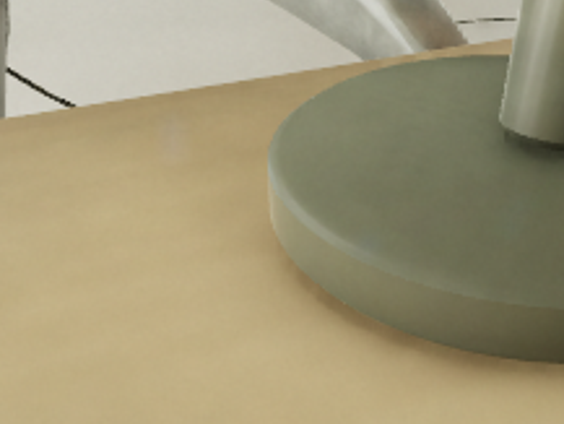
Taking depth into account, what's the distance between the point at (269, 279) and the table lamp at (437, 172)?
Answer: 72 mm
Estimate how far from the lens the point at (248, 417) is.
Answer: 296 mm
the depth at the table lamp at (437, 172)?
Answer: 356 mm
Depth estimate for the point at (419, 139), please.
Answer: 379 mm
Is the point at (29, 300) located more distant from the camera compared to the point at (432, 27)?
Answer: No
